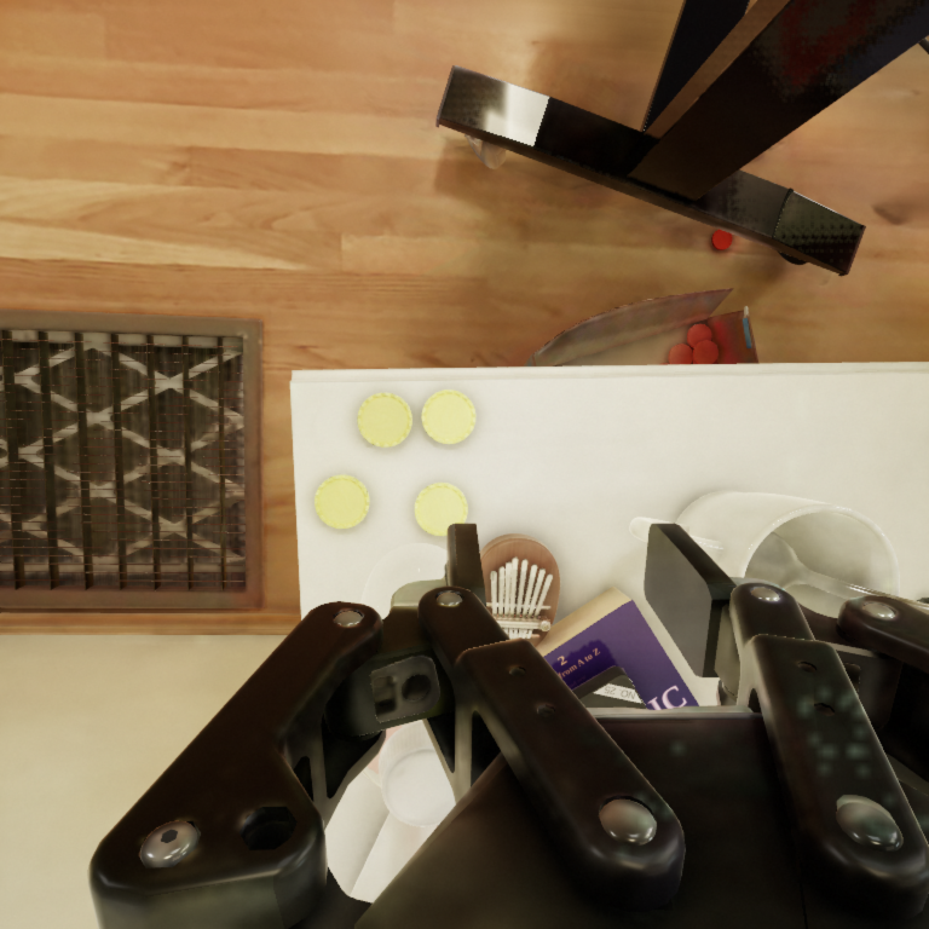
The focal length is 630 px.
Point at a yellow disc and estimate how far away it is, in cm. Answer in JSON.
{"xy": [336, 507], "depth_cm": 37.1}
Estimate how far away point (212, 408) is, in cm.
100.1
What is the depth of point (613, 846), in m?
0.063
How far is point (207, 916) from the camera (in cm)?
6.4
